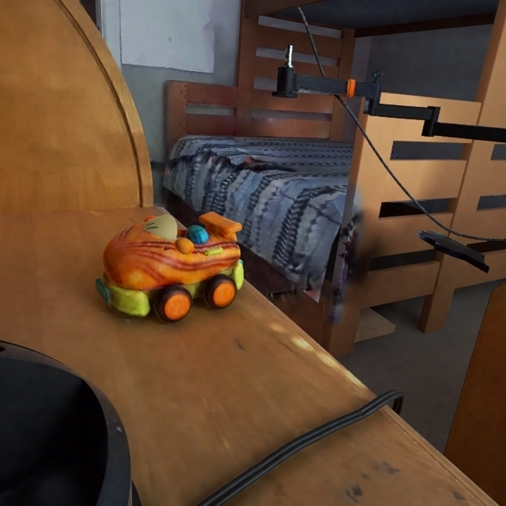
Estimate the orange toy car's real width, not how big it looks in the image. (in m) Answer in a sentence.
=> To grasp the orange toy car, the gripper must open about 0.114 m.
How far from the camera would you say the orange toy car is, in m? Answer in a sentence.
=> Measured from the camera, the orange toy car is 0.311 m away.
